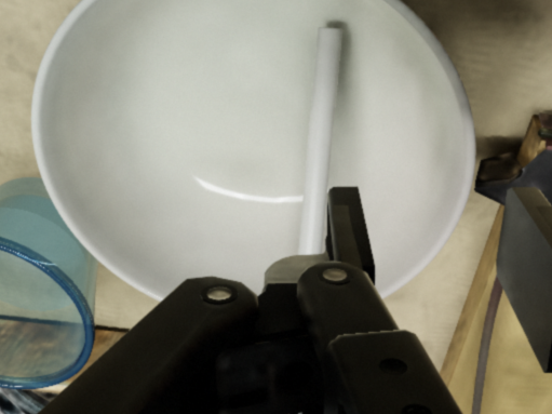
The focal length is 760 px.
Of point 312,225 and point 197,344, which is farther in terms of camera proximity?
point 312,225

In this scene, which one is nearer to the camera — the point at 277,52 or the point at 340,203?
the point at 340,203

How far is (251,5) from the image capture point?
0.258 meters

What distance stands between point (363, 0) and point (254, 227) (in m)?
0.104

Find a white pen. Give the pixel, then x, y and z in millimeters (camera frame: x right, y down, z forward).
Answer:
[331, 49], at (18, -52, 251)

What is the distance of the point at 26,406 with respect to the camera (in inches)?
13.66

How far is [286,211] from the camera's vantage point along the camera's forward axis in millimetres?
303

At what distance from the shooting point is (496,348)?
12.70 inches

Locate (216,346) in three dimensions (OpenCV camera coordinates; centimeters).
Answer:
(-0.9, 2.0, 10.9)

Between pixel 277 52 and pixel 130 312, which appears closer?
pixel 277 52

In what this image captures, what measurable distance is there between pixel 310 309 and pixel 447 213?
0.147m

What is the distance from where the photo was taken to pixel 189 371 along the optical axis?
10.4cm

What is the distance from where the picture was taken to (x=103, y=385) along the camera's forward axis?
96 mm

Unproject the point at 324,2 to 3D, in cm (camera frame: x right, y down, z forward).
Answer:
(1.6, -6.7, 25.1)

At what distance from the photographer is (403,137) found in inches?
10.74

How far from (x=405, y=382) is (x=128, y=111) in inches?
8.32

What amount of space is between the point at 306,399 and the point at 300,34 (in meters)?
0.168

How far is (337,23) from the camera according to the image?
0.257m
